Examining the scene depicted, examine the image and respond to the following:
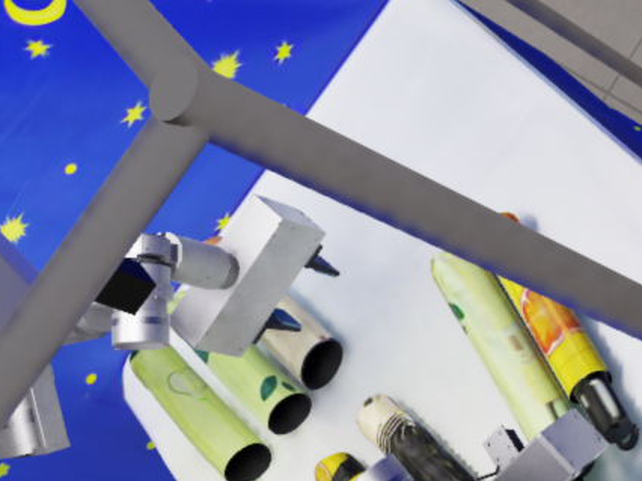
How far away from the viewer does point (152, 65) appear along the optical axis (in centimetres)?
58.5

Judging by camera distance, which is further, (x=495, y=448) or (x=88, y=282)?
(x=495, y=448)

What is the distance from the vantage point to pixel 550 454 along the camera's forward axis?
149.3 cm

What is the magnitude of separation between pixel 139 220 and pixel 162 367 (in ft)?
4.69

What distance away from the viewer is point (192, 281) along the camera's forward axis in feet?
5.41

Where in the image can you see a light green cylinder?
[231,456]

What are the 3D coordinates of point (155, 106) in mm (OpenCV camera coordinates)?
(-53, -43, 575)

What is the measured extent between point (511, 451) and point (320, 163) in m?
1.02

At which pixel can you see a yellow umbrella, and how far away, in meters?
(612, 416), 1.622 meters

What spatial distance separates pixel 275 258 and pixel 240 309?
0.06m

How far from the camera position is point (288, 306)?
6.246 ft

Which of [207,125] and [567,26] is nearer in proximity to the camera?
[207,125]

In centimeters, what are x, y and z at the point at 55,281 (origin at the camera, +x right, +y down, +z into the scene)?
(-8.7, 1.3, 58.8)

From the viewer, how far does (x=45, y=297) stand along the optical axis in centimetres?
58.9

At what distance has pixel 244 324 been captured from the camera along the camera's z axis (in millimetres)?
1751

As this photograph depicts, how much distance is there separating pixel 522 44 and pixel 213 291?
0.54m

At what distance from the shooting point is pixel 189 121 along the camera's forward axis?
57.0 centimetres

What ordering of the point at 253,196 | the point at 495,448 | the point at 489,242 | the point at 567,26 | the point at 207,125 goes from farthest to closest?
the point at 567,26
the point at 253,196
the point at 495,448
the point at 489,242
the point at 207,125

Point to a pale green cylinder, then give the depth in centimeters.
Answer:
(528, 371), 168.1 centimeters

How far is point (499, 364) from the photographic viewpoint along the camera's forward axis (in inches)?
66.92
